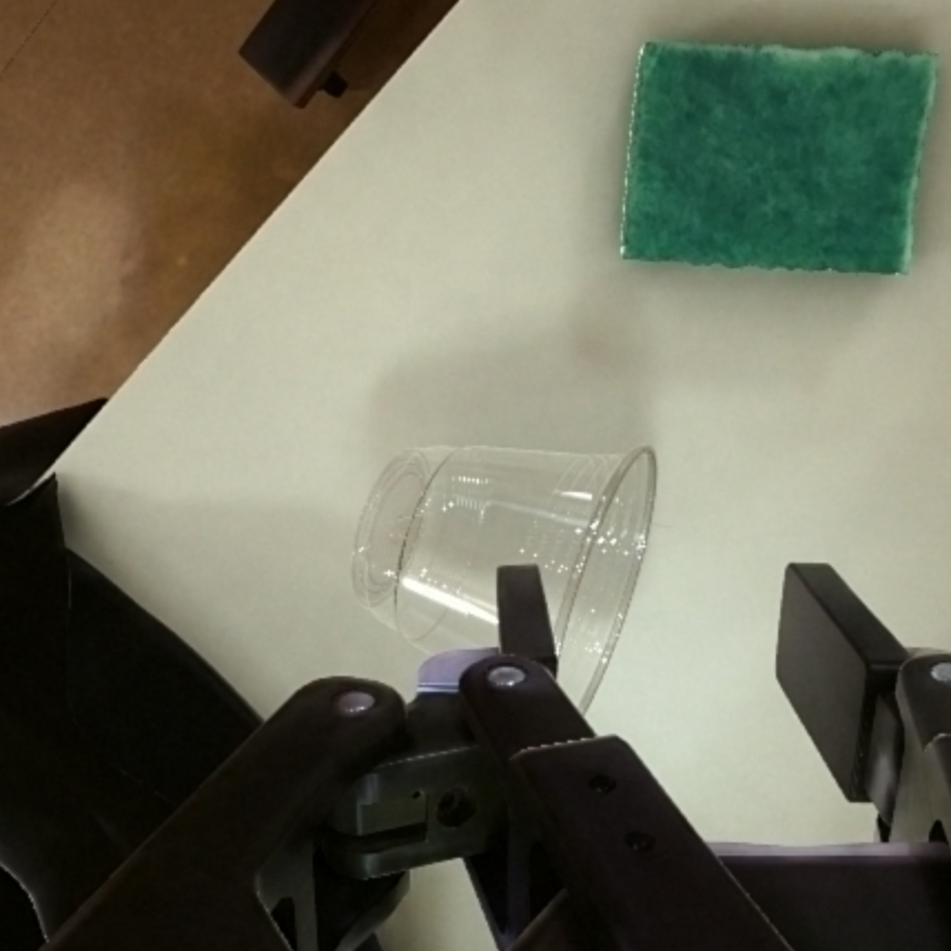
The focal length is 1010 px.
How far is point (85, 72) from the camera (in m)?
1.09
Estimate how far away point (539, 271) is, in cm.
32.7
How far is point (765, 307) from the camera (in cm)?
31.9
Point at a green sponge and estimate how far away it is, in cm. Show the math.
Pixel: (788, 131)
Endpoints: (629, 148), (919, 164)
Size in the image = √((919 − 629)² + (164 − 148)²) = 290 px
Physical size ≈ 8.1 cm
Depth = focal length × physical size / size in the image = 1010 × 8.1 / 290 = 28.2 cm
